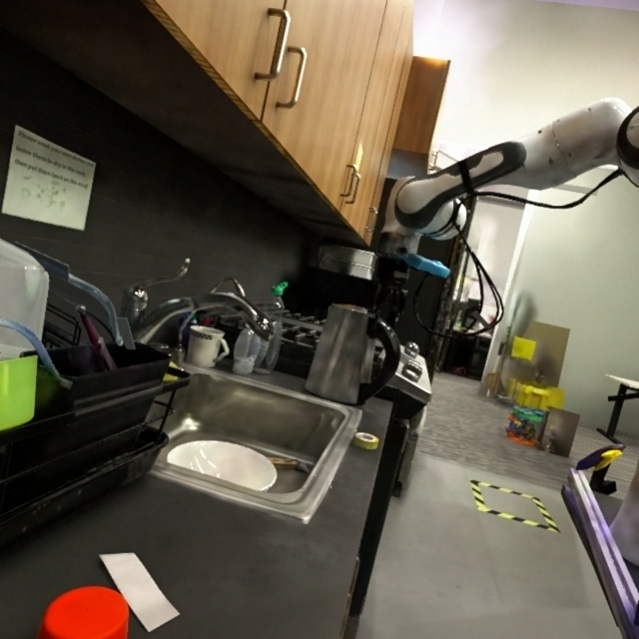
d(the black dish rack at (81, 490), the tap spout at (151, 326)) ... 17 inches
d(the cabinet door at (390, 100), the silver kettle at (346, 353)) ... 60 inches
d(the surface at (424, 144), the surface at (307, 83)) ... 71 inches
d(the surface at (3, 48), the surface at (228, 304)) ... 18 inches
d(the surface at (356, 140), the surface at (215, 156)) ... 24 inches
depth of the black dish rack at (81, 490) ... 17 inches
range to the cabinet door at (390, 100) ... 84 inches
